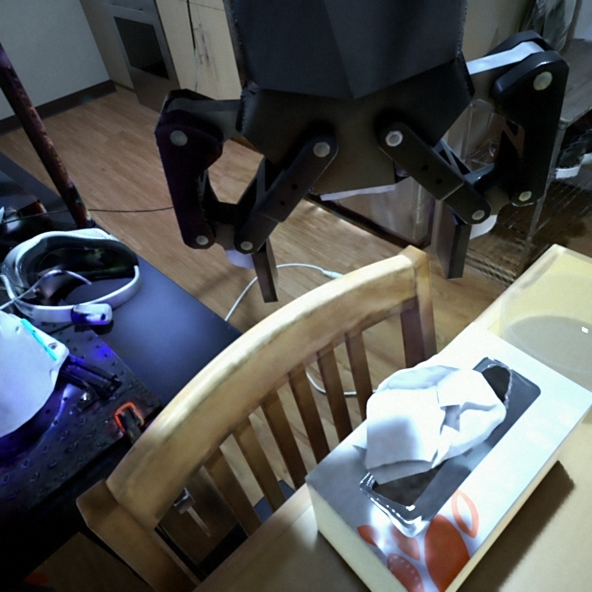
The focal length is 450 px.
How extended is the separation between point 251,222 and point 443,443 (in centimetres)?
24.6

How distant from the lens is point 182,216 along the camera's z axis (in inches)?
7.16

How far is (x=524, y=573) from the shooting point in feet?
1.28

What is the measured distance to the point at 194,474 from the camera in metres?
0.46

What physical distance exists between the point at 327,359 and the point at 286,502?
17.6 centimetres

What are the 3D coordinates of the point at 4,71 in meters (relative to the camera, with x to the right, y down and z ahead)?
(-0.461, -0.355, 0.708)

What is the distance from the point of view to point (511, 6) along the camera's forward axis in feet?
4.60

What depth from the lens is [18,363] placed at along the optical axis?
53.6 centimetres

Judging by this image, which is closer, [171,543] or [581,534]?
[581,534]

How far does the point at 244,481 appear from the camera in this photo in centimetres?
127.6

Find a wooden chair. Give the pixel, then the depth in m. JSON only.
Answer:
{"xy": [103, 507], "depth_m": 0.381}

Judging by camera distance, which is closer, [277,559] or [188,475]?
[277,559]

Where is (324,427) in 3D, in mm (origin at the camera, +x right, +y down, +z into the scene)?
(87, 402, 1365)

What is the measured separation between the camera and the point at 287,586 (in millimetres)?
406

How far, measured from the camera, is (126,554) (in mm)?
411

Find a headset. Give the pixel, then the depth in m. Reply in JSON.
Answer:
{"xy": [70, 251], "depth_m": 0.777}

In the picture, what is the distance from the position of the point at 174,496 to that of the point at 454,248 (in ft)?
1.25

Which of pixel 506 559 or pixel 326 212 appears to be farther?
pixel 326 212

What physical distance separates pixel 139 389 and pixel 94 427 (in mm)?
71
